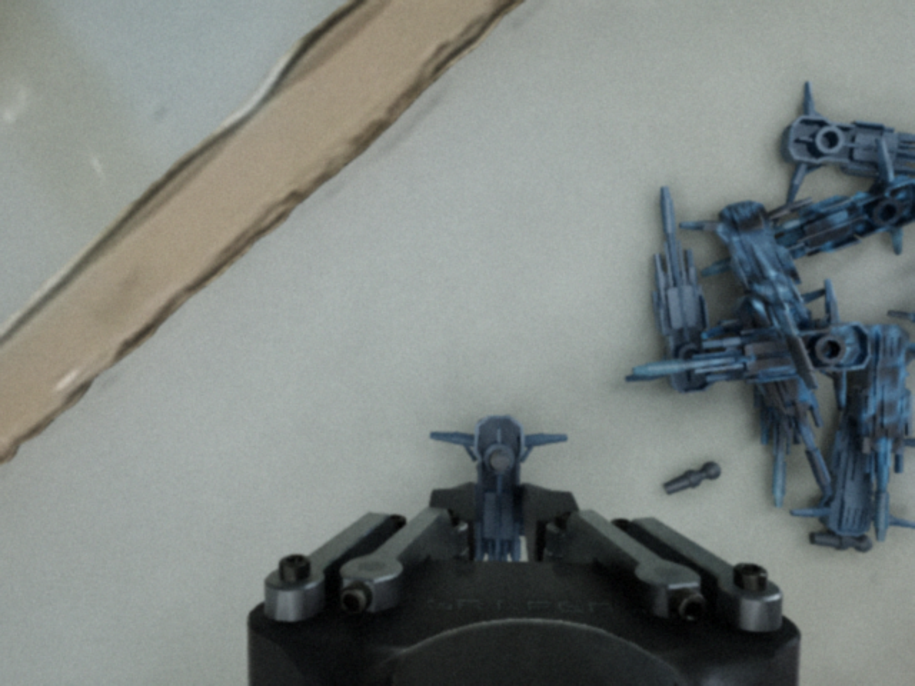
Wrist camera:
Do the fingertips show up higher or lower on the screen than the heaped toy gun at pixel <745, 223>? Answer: Lower.
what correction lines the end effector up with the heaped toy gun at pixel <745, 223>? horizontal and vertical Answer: 0.090 metres to the right; 0.093 metres up.
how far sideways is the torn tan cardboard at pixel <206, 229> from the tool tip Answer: 0.115 metres to the left.
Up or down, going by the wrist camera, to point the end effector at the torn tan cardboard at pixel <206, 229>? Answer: Up.
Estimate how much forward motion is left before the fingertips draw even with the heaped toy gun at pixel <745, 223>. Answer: Approx. 0.022 metres.
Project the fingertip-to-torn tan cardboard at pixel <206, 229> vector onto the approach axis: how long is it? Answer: Approx. 0.040 metres.
